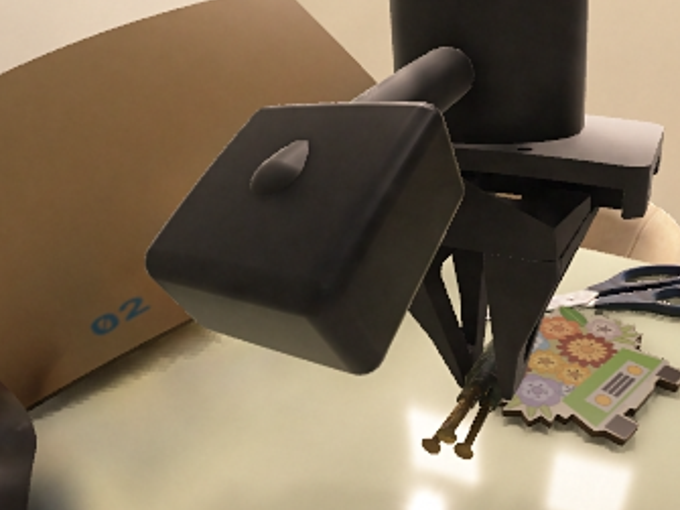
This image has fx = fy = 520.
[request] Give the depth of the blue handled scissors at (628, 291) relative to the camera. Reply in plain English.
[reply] Looks like 322 millimeters.
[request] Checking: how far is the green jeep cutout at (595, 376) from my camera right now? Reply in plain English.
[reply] Estimated at 247 millimeters.
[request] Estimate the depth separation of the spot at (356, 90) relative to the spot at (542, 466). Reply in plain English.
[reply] About 284 millimeters further away.
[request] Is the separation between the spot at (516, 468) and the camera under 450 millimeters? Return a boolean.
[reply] True
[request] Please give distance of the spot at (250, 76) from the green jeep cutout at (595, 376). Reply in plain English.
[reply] It comes to 412 millimeters.
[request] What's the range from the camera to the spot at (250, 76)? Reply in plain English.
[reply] It's 494 millimeters away.
